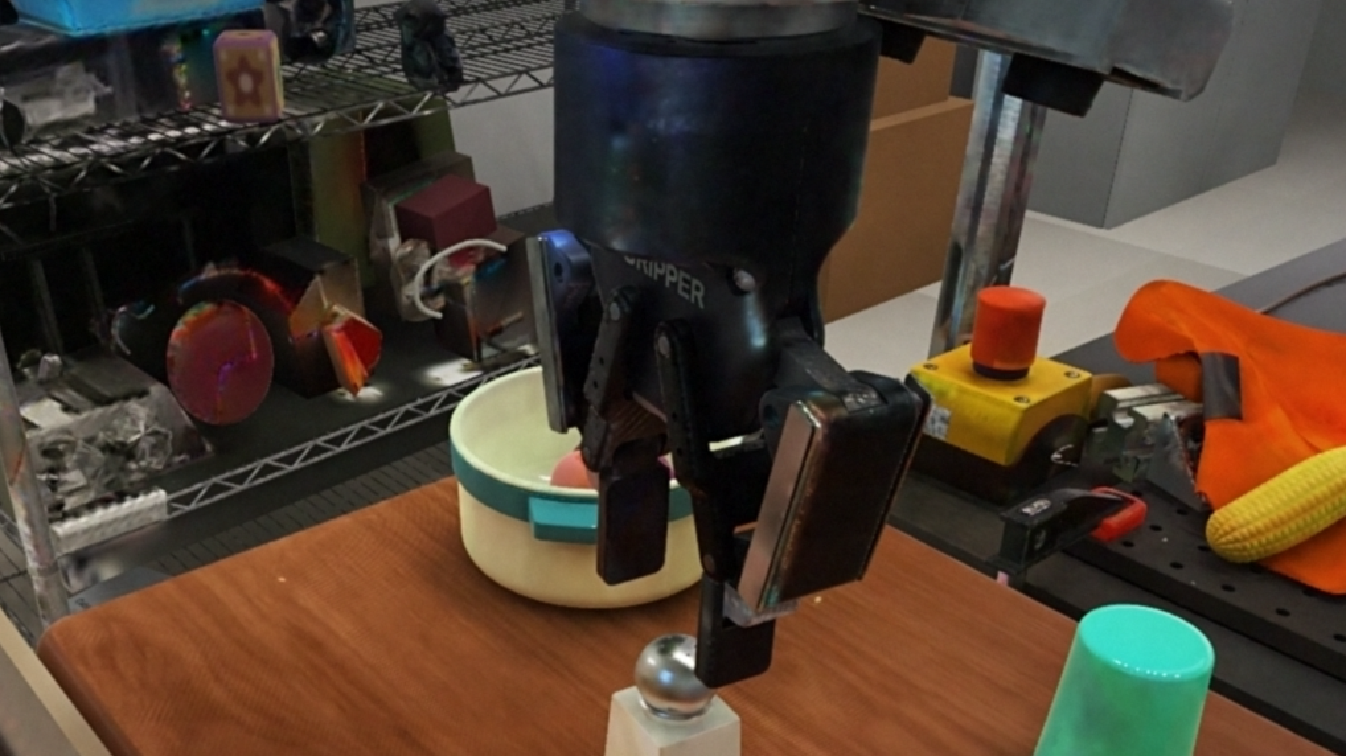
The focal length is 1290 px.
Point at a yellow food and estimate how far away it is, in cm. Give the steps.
Position in the image: (1254, 514)
Opposite edges: (1276, 475), (1311, 536)
Size in pixels = √((1311 − 1276)² + (536 − 475)²) = 70 px
Physical size ≈ 3.2 cm
Depth = focal length × physical size ÷ size in pixels = 1290 × 3.2 ÷ 70 = 59.0 cm
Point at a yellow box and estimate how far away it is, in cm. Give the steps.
Position in the image: (1038, 432)
Opposite edges: (999, 505), (1002, 286)
Size in pixels = √((1002 − 999)² + (505 − 286)²) = 219 px
Physical size ≈ 11.8 cm
Depth = focal length × physical size ÷ size in pixels = 1290 × 11.8 ÷ 219 = 69.5 cm
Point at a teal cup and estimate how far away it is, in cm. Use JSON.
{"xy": [1137, 730], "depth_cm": 40.0}
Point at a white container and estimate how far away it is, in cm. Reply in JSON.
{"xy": [656, 735], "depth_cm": 38.5}
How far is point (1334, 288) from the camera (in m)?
0.984
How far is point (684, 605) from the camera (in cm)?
54.1
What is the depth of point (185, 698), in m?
0.493
